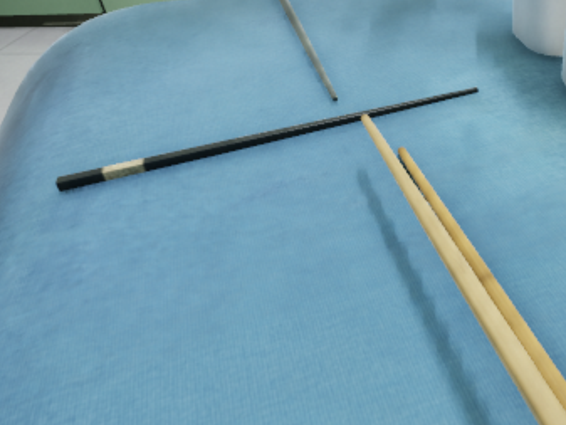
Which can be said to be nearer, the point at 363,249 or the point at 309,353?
the point at 309,353

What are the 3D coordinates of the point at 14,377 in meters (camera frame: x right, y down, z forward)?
(-0.095, 0.058, 0.234)

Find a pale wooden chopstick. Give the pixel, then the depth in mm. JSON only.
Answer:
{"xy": [492, 326], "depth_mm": 158}

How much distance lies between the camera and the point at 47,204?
0.316m

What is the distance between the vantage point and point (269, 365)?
0.211m

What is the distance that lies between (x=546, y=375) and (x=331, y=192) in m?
0.134

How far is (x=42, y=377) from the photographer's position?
230mm

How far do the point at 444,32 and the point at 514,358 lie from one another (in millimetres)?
310

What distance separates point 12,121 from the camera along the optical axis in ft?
1.444

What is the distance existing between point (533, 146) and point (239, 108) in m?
0.181

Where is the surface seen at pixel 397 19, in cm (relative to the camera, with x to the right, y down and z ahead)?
(9.2, -15.7, 42.9)

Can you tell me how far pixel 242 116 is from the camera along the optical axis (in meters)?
0.349

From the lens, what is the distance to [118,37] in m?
0.482

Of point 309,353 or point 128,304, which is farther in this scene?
point 128,304

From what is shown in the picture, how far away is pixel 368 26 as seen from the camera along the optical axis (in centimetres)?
42.7

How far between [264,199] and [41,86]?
261 millimetres

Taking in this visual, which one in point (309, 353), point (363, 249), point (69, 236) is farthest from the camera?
point (69, 236)

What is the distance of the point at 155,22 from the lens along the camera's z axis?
1.634 ft
